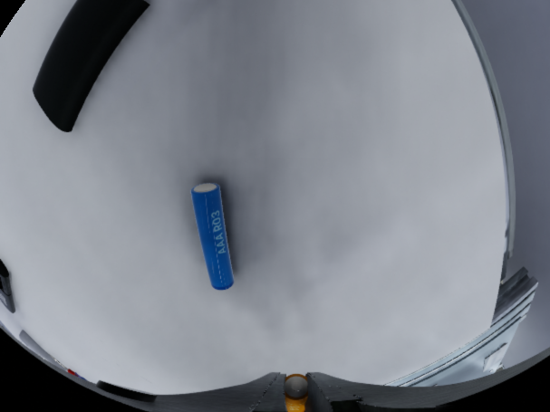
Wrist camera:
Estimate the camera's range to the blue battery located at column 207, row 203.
About 7.2 cm
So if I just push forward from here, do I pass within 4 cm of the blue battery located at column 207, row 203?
No
